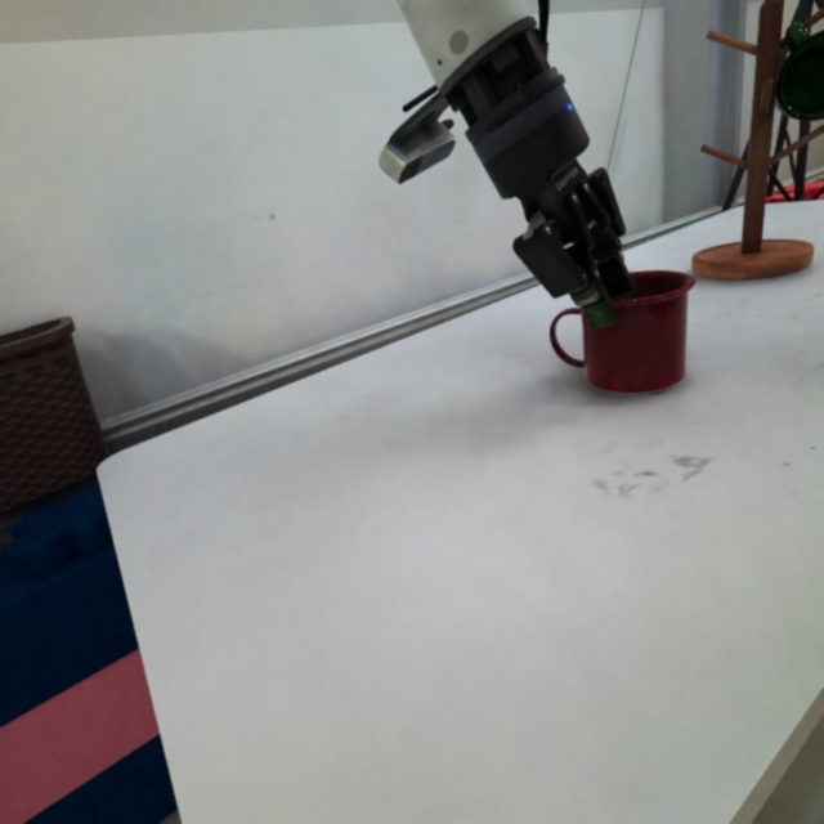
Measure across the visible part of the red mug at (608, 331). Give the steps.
True size ≈ 12.3 cm
Opposite edges: (550, 331), (687, 331)
Apparent size = 687 − 550 = 137 px
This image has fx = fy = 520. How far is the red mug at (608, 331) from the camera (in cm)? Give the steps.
Depth = focal length × true size / apparent size = 520 × 12.3 / 137 = 46.7 cm
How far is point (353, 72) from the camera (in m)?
0.853
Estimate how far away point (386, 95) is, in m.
0.894
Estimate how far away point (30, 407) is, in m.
0.618
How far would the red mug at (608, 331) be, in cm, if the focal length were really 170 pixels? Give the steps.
Depth = focal length × true size / apparent size = 170 × 12.3 / 137 = 15.3 cm
